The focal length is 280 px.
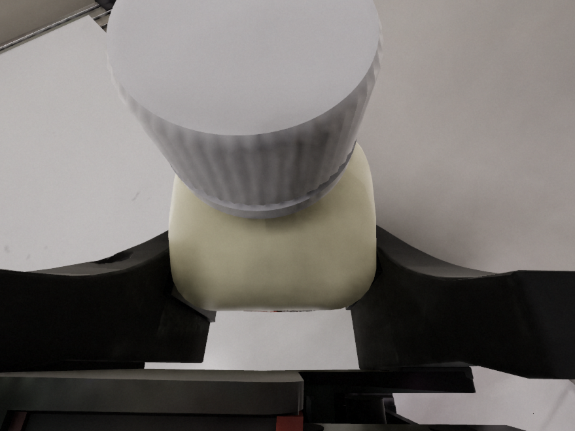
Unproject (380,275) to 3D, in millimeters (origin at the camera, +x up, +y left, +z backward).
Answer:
(-19, -29, -85)

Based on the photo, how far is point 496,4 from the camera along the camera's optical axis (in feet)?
0.441

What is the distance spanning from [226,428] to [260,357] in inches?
11.02

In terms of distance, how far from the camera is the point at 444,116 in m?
0.187

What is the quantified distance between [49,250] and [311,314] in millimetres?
310

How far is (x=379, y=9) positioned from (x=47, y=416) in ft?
0.737

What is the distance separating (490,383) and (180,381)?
34.5 centimetres

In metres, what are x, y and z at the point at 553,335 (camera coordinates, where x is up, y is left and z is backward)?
(-0.014, -0.031, -0.031)

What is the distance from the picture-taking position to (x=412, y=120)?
0.208 metres

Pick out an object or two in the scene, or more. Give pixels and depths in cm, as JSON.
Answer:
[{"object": "bottle", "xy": [277, 69], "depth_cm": 2.8}]

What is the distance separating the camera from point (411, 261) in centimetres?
7.4

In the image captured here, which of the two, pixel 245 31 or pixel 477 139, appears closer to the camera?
pixel 245 31

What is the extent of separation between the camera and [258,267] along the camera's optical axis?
0.194 ft

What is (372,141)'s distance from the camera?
0.253 m

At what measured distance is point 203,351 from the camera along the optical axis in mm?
119

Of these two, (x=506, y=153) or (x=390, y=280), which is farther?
(x=506, y=153)

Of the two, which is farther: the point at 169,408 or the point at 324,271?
the point at 324,271

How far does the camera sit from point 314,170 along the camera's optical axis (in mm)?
35
